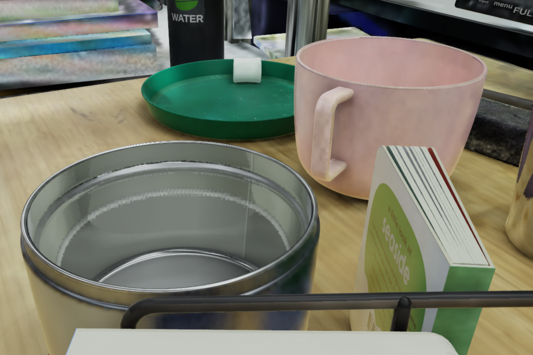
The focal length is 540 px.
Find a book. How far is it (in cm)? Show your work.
Location: (54, 71)
Edges: (39, 54), (42, 85)
Size in pixels = sqrt((42 - 39)**2 + (85 - 54)**2) = 31 px
Real size ~ 3.7 cm
Depth = focal length * real size / size in pixels = 540 * 3.7 / 31 = 64.5 cm
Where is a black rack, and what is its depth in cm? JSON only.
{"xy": [501, 298], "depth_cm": 12.6}
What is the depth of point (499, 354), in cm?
25.9
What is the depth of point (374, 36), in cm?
42.4
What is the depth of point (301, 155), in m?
0.395
